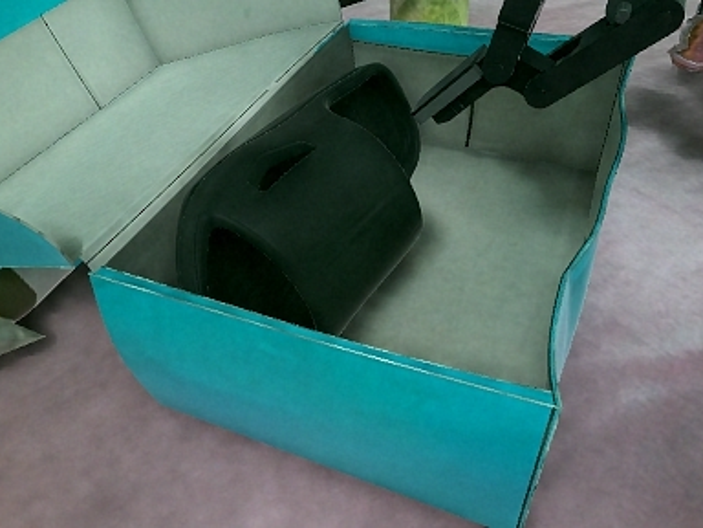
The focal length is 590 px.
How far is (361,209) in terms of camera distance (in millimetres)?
304

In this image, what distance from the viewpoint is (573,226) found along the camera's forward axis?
388 millimetres

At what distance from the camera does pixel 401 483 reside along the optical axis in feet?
0.853

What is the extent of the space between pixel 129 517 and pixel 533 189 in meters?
0.322

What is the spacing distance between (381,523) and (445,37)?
30.6 cm

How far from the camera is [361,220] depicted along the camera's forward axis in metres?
0.304

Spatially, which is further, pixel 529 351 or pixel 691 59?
pixel 691 59

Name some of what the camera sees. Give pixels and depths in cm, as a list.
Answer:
- black slide (357, 204): 30.4 cm

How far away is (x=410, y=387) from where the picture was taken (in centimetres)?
20.7

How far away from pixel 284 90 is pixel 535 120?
0.600 feet

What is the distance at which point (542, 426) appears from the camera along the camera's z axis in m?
0.195

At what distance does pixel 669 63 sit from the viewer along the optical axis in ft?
1.805

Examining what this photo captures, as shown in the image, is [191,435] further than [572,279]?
Yes

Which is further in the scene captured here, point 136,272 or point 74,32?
point 74,32

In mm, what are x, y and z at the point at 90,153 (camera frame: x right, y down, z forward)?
(-171, -73, 388)

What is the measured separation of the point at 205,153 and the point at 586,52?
7.40 inches

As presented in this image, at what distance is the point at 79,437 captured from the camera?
306 mm

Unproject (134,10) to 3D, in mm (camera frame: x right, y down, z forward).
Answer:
(-183, -215, 501)
